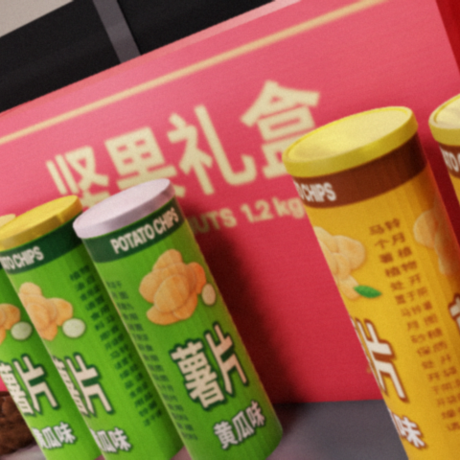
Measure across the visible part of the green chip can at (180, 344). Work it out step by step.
Actual size: about 6.8 cm
Edge pixels: (143, 362), (232, 320)
Apparent size = sqrt((232 - 143)^2 + (362 - 320)^2) = 98 px
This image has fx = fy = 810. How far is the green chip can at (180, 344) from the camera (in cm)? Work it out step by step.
Depth = focal length * actual size / apparent size = 810 * 6.8 / 98 = 56.2 cm
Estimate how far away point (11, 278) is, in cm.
58.6
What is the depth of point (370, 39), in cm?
46.2
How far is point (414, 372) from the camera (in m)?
0.448
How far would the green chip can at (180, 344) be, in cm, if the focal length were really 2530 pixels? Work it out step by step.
Depth = focal length * actual size / apparent size = 2530 * 6.8 / 98 = 175.6 cm
